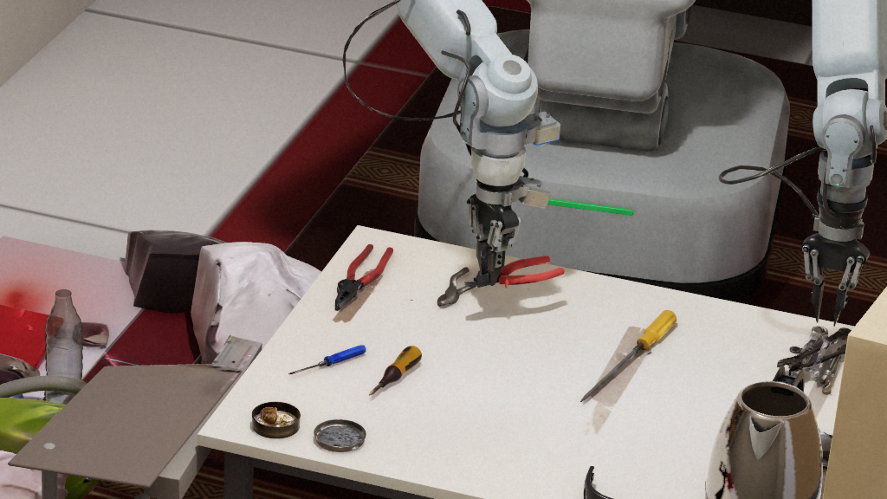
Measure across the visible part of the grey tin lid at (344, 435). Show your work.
Physical size ≈ 7.1 cm
Edge pixels: (313, 435), (366, 435)
Apparent size = 366 − 313 = 53 px
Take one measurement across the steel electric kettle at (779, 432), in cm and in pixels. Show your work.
Physical size ≈ 13.0 cm
Edge pixels: (718, 432), (819, 432)
Apparent size = 819 − 718 = 101 px
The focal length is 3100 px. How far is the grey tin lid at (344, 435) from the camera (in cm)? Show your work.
Depth = focal length × physical size ÷ apparent size = 3100 × 7.1 ÷ 53 = 415.3 cm
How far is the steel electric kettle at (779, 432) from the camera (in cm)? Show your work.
Depth = focal length × physical size ÷ apparent size = 3100 × 13.0 ÷ 101 = 399.0 cm
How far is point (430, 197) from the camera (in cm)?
503.2
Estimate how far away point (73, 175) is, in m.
5.485
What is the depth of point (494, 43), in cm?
427.4
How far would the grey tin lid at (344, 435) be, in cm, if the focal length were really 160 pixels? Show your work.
Depth = focal length × physical size ÷ apparent size = 160 × 7.1 ÷ 53 = 21.4 cm
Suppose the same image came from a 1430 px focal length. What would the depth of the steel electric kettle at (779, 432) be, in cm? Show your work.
Depth = focal length × physical size ÷ apparent size = 1430 × 13.0 ÷ 101 = 184.1 cm
